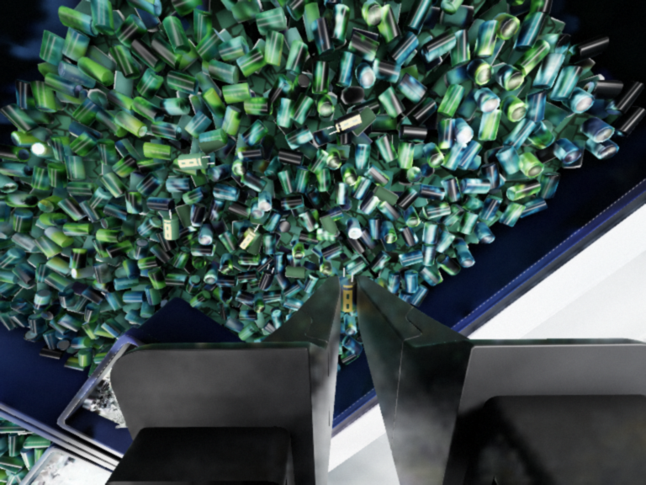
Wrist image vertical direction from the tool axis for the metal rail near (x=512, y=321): Down
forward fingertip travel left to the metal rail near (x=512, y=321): 2.0 centimeters
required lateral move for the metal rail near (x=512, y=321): Right
